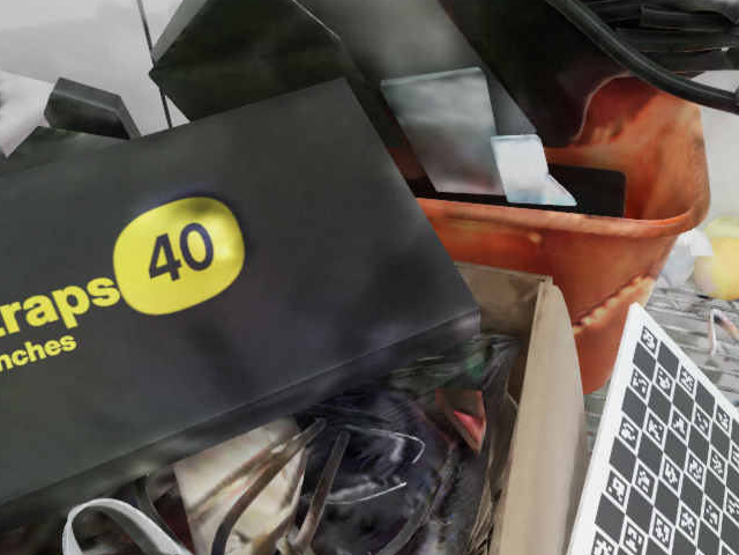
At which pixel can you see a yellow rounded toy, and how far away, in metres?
(726, 243), 0.720 metres

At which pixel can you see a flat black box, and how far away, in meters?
(61, 390), 0.355 meters

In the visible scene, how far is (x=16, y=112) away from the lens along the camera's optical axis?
0.859 m

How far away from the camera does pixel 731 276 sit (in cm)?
71.2

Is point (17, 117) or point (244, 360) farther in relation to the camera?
point (17, 117)

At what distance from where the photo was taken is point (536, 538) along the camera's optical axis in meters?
0.347

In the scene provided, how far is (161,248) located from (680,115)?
1.369ft

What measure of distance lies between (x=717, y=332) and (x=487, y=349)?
0.473 metres

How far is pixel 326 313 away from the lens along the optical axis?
36.8cm

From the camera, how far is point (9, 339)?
372 millimetres

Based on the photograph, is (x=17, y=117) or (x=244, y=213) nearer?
(x=244, y=213)

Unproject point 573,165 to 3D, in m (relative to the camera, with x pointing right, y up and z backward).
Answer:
(0.164, 0.089, -0.680)

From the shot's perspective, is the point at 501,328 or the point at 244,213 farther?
the point at 501,328

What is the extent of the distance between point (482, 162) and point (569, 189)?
11.9 cm

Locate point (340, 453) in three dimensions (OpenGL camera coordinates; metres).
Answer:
(-0.013, -0.082, -0.404)

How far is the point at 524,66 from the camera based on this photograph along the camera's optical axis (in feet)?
2.024

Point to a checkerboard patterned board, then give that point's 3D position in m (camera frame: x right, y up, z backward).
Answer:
[693,547], at (0.182, -0.152, -0.455)

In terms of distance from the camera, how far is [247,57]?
1.852 feet

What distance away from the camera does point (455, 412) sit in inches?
16.63

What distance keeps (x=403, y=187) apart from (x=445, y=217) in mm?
145
